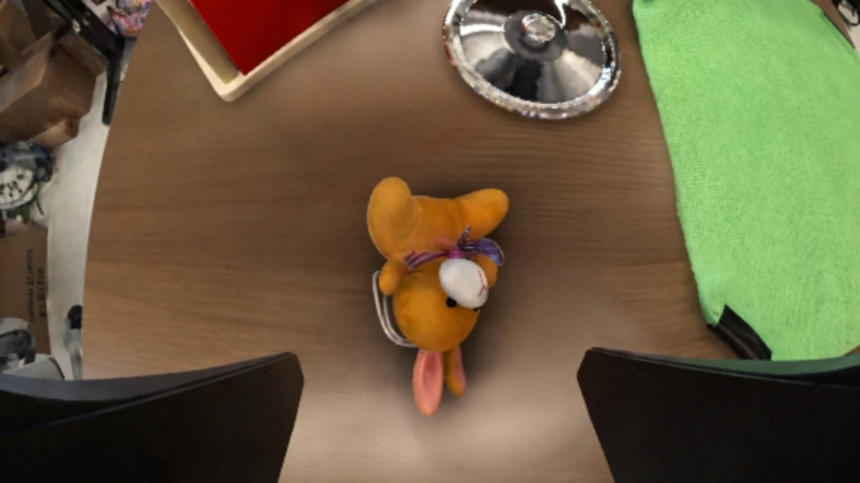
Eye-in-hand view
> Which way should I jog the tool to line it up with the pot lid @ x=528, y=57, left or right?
right
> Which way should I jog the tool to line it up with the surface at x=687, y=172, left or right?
right
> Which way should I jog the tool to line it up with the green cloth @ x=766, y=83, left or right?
right
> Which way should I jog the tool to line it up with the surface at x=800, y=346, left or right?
right
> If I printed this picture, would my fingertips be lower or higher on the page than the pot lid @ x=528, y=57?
lower
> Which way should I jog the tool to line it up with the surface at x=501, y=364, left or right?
right
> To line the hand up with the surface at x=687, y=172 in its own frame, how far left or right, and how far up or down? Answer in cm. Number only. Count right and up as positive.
13.1, 1.6
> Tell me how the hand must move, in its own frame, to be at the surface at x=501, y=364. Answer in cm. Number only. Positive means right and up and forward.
2.9, -5.1, 4.2
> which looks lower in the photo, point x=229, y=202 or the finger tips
the finger tips
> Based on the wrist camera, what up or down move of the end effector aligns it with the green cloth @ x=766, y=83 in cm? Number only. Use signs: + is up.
6.7
